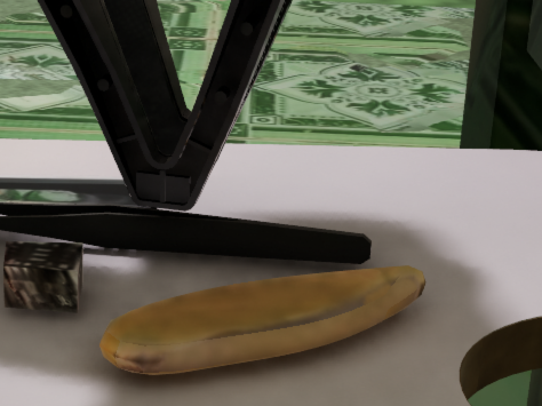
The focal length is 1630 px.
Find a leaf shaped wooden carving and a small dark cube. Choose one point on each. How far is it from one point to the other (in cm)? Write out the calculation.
Leaf shaped wooden carving: at (140, 333), depth: about 32.2 cm
Small dark cube: at (47, 278), depth: about 34.9 cm
Difference in the image plane: about 2.4 cm
Depth difference = 34.9 - 32.2 = 2.7 cm
Total distance = sqrt(difference in the image plane^2 + depth difference^2) = sqrt(2.4^2 + 2.7^2) = 3.6 cm
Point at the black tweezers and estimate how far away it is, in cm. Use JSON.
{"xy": [152, 224], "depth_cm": 38.2}
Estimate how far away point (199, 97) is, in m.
0.351
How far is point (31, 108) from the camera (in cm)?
131.7
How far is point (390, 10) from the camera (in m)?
1.646
